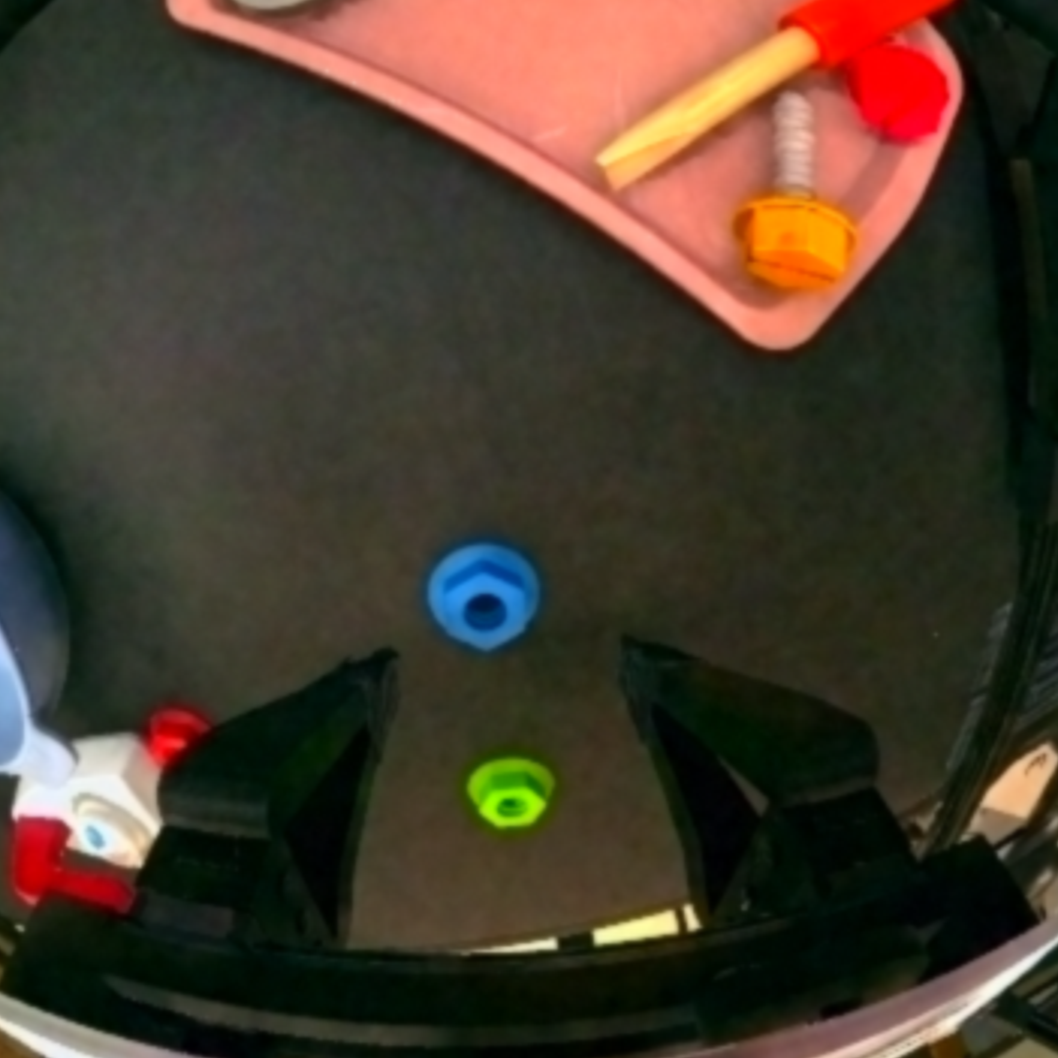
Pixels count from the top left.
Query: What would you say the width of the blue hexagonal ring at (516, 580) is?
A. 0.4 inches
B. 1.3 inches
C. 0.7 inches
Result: B. 1.3 inches
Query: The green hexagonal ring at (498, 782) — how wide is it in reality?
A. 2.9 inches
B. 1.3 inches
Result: B. 1.3 inches
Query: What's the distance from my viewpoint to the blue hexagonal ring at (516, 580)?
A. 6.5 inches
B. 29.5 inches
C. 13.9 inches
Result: A. 6.5 inches
